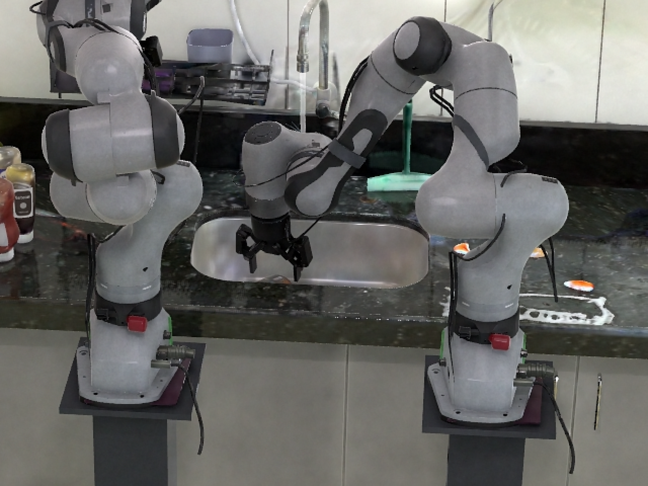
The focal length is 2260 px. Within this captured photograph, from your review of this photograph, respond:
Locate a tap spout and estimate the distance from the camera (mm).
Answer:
[325, 89], 4516 mm

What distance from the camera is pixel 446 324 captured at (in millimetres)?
4119

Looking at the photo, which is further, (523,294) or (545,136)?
(545,136)

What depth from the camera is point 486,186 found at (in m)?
3.761

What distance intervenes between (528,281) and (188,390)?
74.1 centimetres

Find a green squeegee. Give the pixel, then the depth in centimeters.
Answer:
(400,178), 459.9 centimeters

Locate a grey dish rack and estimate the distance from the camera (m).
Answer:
[214,82], 4.503 m

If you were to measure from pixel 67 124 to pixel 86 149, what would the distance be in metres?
0.049

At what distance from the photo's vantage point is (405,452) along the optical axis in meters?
4.353

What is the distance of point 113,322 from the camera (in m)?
3.880

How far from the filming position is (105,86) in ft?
11.472

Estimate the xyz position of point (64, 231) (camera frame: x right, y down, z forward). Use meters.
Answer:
(-0.507, -0.023, 4.420)

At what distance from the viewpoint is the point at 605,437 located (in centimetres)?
430.9

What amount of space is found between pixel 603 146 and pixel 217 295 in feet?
2.970

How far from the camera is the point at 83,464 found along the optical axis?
4.415 meters

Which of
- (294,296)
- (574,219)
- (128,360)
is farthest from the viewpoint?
(574,219)

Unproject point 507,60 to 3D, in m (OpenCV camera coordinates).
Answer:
(0.315, -0.313, 3.881)

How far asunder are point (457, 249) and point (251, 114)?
0.543 m

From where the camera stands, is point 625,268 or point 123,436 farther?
point 625,268

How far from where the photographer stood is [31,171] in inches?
169.89
